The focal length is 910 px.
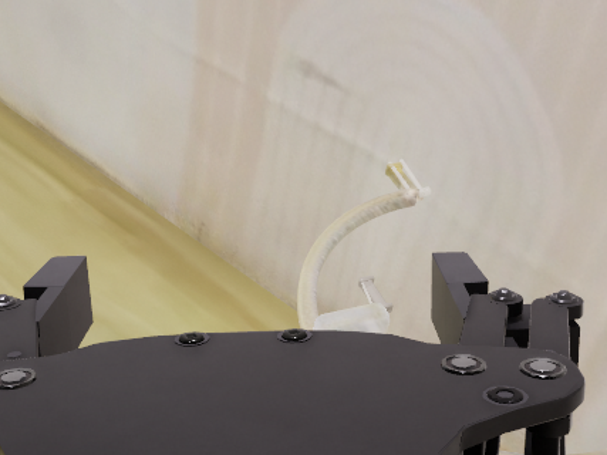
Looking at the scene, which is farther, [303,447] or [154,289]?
[154,289]

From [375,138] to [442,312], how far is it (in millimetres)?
266

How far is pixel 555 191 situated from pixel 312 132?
131 mm

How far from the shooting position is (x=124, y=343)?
0.435 ft

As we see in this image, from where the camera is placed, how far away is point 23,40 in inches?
24.13

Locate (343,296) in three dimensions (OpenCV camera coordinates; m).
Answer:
(0.022, 0.038, 0.504)

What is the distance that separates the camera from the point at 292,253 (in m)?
0.521

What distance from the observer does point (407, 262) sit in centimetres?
45.0

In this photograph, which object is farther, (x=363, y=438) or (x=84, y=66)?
(x=84, y=66)

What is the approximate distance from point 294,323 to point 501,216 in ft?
0.499

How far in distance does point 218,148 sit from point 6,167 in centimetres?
16.1

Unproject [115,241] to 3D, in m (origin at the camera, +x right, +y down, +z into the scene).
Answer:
(-0.113, 0.008, 0.545)

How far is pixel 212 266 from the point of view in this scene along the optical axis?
1.771 feet

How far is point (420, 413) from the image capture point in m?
0.109

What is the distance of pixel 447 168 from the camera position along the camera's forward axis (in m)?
0.413

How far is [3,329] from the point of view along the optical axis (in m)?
0.150

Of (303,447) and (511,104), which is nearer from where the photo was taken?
(303,447)
